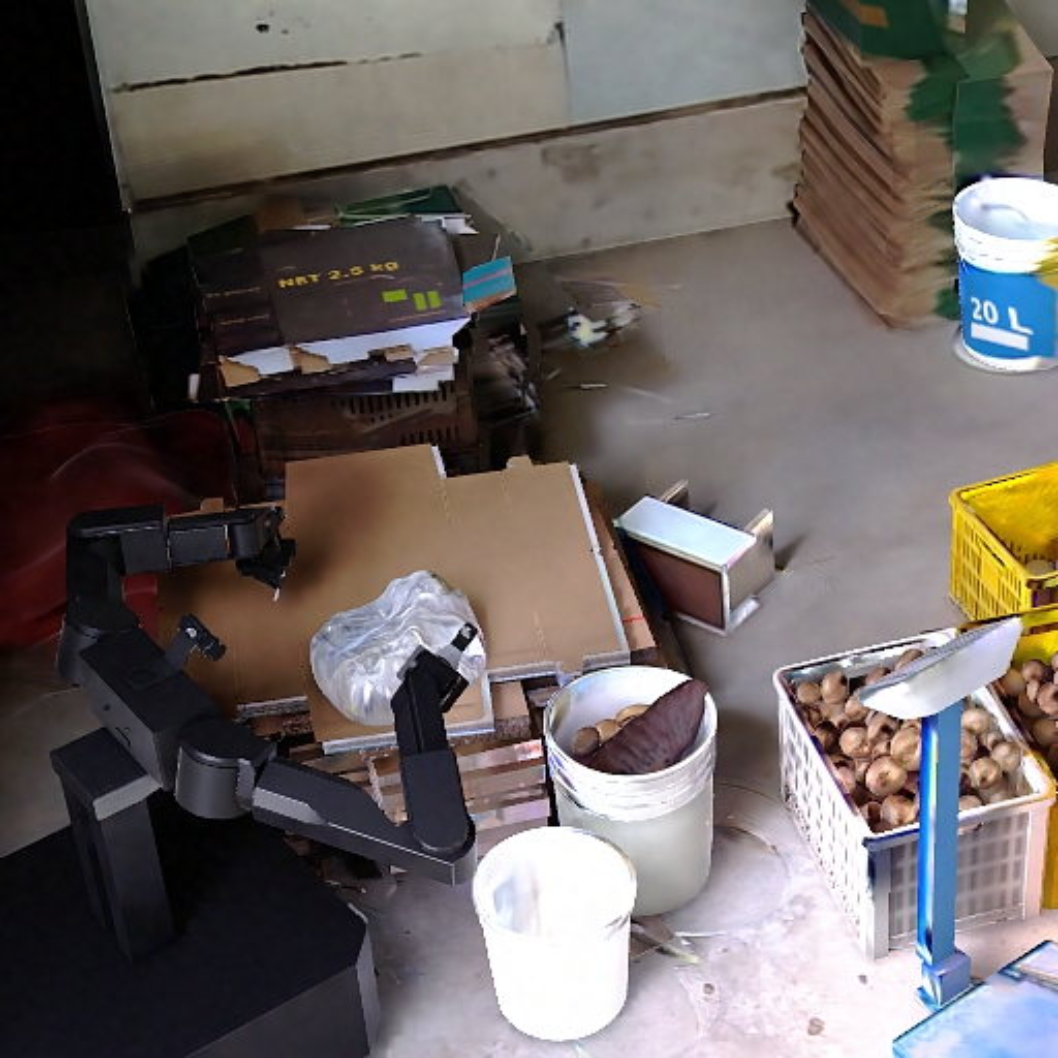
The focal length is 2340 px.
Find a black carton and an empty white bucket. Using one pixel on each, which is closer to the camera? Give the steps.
Black carton: pixel (319, 288), depth: about 482.3 cm
Empty white bucket: pixel (525, 908), depth: about 404.2 cm
Compare the depths: 404.2 < 482.3
Closer to the camera: empty white bucket
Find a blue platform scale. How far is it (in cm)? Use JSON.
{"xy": [1009, 1023], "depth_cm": 374.8}
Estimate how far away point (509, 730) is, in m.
4.165
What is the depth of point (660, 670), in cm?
416.2
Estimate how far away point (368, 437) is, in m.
4.916
